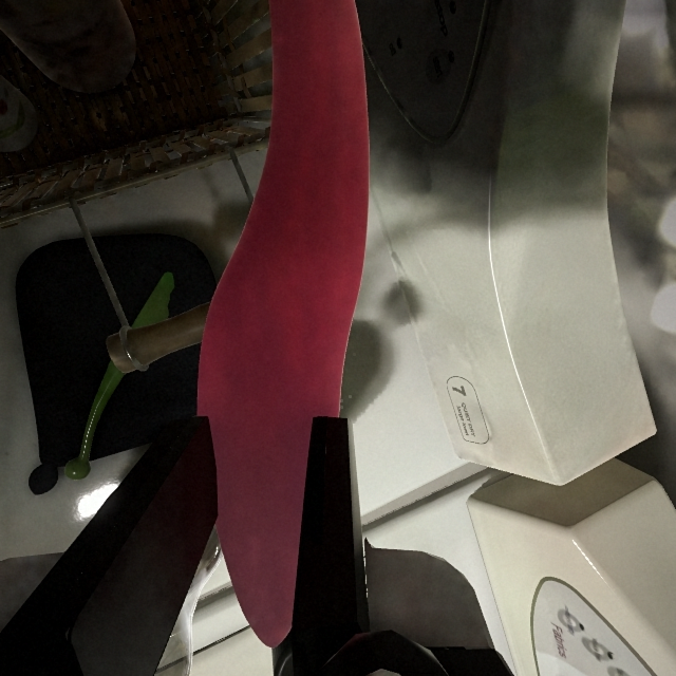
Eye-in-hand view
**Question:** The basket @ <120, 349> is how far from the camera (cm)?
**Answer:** 17.0

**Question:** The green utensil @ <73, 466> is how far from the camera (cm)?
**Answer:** 26.4

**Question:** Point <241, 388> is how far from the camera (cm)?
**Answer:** 7.0

